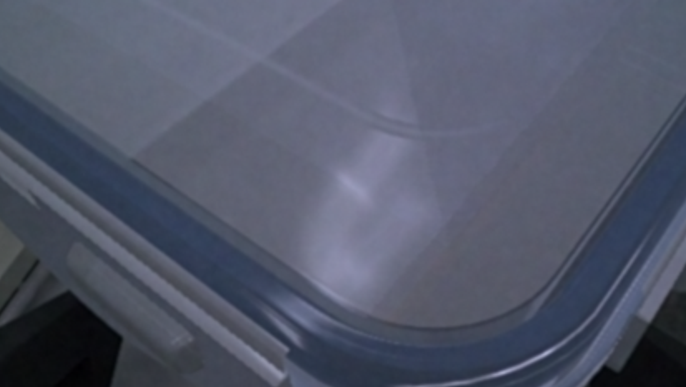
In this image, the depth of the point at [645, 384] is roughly 4 inches.
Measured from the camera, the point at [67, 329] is 4 inches away.
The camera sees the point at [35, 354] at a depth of 3 inches.
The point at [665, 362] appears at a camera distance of 4 inches.
